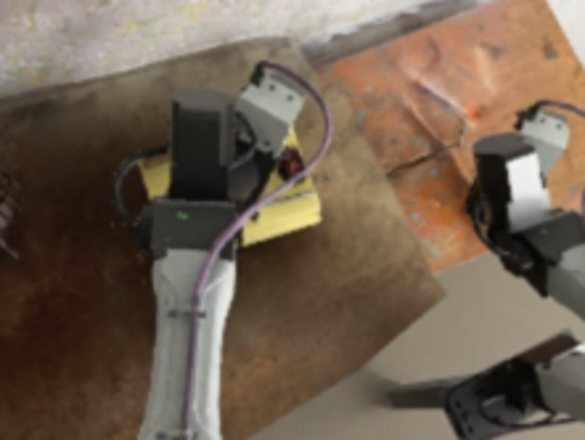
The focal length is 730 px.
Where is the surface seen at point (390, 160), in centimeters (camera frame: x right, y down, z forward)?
(13.9, -8.3, 102.1)

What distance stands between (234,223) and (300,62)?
491 mm

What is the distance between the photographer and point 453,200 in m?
1.01

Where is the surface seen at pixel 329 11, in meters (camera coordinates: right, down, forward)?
(0.054, -0.291, 1.031)

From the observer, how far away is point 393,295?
97.2 cm

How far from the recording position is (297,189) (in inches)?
35.83

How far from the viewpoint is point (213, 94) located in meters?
0.66

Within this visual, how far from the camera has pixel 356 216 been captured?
0.99 meters

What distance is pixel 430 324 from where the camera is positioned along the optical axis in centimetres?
171.6

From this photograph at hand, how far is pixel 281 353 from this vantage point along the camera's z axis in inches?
37.24

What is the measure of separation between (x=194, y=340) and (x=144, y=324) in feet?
1.39

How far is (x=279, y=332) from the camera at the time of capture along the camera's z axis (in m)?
0.94

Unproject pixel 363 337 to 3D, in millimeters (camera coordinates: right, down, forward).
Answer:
(98, 160, 976)

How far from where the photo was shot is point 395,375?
1.68 metres

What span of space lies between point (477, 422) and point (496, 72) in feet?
1.67
